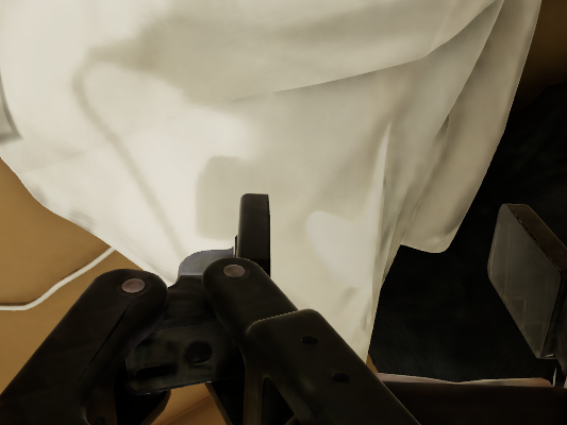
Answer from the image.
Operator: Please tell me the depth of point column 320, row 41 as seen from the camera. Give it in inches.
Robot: Its depth is about 8.2 inches.
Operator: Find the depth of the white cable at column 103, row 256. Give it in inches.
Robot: It's 17.2 inches away.
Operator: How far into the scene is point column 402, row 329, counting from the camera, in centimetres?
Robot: The camera is 39.6 centimetres from point column 402, row 329.
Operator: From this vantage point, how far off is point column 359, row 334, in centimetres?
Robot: Estimated at 30.9 centimetres.
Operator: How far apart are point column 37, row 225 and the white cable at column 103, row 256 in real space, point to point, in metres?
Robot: That's roughly 0.048 metres.
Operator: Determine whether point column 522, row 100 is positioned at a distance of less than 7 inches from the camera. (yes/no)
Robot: no
